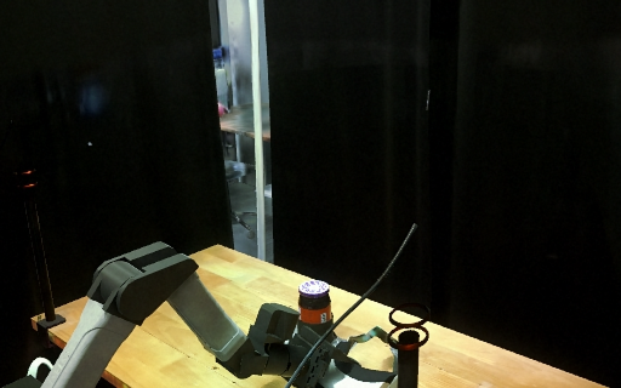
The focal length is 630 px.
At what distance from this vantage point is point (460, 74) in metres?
1.609

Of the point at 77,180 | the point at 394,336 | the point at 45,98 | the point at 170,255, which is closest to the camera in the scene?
the point at 170,255

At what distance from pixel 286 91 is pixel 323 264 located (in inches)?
22.94

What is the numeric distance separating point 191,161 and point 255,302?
21.03 inches

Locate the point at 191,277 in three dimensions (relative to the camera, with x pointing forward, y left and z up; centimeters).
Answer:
(92.5, 17.5, -12.2)

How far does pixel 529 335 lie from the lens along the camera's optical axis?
1597mm

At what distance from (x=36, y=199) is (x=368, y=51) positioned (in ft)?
3.039

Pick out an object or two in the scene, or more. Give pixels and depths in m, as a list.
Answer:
- jar (318,311): 1.339 m

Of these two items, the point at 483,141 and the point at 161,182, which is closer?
the point at 483,141

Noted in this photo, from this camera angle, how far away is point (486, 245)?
1.634 metres

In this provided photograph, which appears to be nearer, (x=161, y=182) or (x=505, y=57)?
(x=505, y=57)

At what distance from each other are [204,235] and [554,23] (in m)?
1.185

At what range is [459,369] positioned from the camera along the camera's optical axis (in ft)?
4.226

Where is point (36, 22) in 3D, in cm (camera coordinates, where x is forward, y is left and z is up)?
(147.0, 63.8, 40.0)

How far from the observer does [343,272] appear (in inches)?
78.29

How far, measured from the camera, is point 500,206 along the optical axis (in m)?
1.575

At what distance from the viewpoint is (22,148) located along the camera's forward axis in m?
1.495

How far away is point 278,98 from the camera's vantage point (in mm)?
1833
